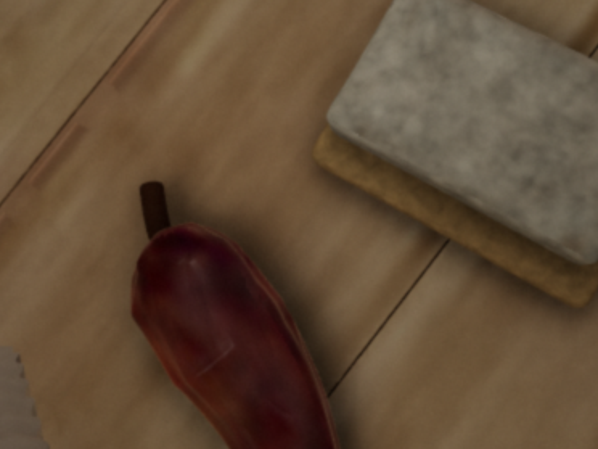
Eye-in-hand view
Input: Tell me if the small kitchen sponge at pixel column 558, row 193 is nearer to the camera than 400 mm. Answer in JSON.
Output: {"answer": true}
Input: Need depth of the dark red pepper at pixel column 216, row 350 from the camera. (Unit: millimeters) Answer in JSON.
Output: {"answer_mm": 237}
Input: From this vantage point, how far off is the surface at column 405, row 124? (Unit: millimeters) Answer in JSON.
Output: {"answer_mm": 241}
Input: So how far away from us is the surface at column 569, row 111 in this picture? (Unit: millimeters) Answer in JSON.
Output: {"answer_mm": 233}
